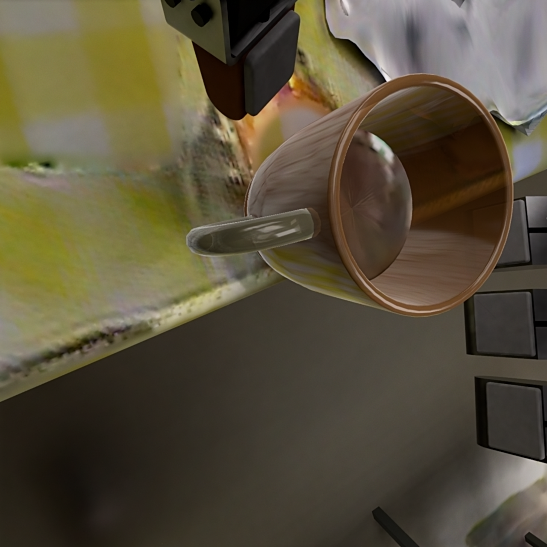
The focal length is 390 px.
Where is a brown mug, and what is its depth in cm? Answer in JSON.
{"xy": [370, 230], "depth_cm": 17.2}
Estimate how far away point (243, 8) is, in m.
0.088
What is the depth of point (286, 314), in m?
1.042
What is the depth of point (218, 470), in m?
1.005
